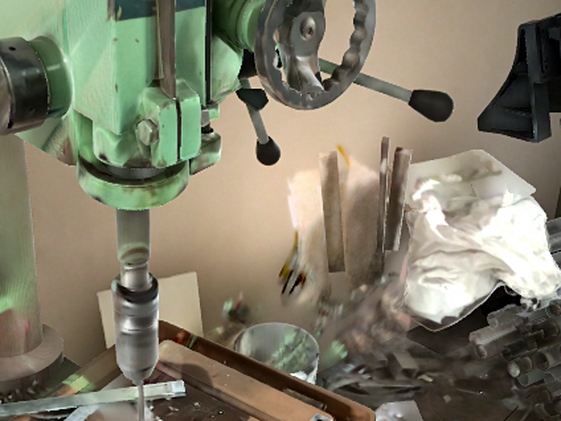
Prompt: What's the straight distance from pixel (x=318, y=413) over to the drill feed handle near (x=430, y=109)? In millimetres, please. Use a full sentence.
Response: The estimated distance from the drill feed handle near (x=430, y=109) to pixel (x=318, y=413) is 388 millimeters.

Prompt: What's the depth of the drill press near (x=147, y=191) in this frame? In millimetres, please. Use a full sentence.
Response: The camera is separated from the drill press near (x=147, y=191) by 851 millimeters.

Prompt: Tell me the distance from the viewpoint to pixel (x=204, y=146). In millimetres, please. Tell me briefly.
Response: The image puts pixel (x=204, y=146) at a depth of 896 millimeters.

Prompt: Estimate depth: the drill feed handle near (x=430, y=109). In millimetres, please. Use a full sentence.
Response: As far as I can tell, the drill feed handle near (x=430, y=109) is 960 millimeters from the camera.

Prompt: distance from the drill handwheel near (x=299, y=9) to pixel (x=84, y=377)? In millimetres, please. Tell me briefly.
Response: Straight-line distance, the drill handwheel near (x=299, y=9) to pixel (x=84, y=377): 573 millimeters.

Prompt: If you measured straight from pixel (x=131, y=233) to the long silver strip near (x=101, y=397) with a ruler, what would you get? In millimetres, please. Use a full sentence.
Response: The distance from pixel (x=131, y=233) to the long silver strip near (x=101, y=397) is 311 millimeters.

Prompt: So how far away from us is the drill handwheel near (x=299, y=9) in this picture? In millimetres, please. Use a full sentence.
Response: Seen from the camera, the drill handwheel near (x=299, y=9) lies at a depth of 832 millimeters.

